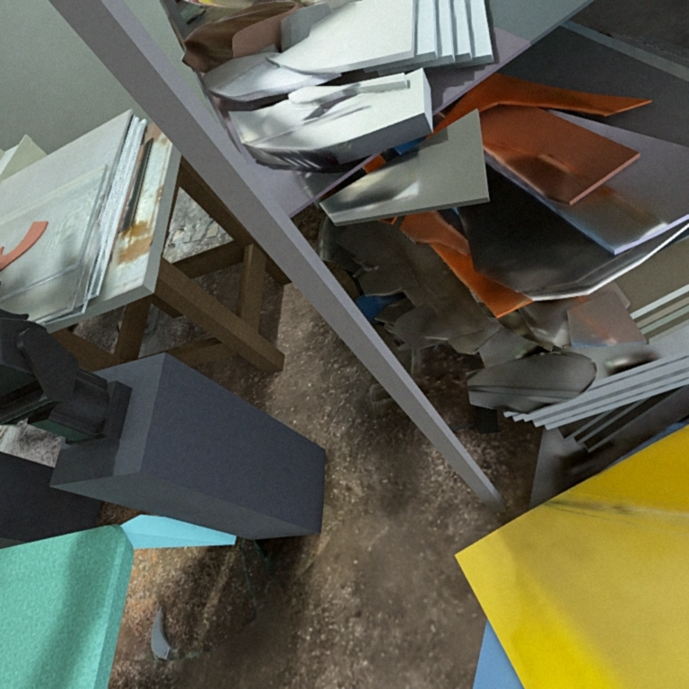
range the point at (218, 422) to the dark plate @ (545, 258) (inches):
16.8
3D dist the point at (593, 489) to the point at (681, 313) (inches):
8.5
distance between the point at (327, 257) and the point at (658, 339) (inches):
20.4
the dark plate @ (545, 258) distance from lens (inches):
18.6
camera distance difference the point at (218, 422) vs the point at (681, 313) (inches):
3.6
the point at (327, 257) or the point at (523, 360) in front:
point at (523, 360)
the point at (602, 498) depth (inches):
22.7
the point at (593, 489) observed depth (inches):
23.1
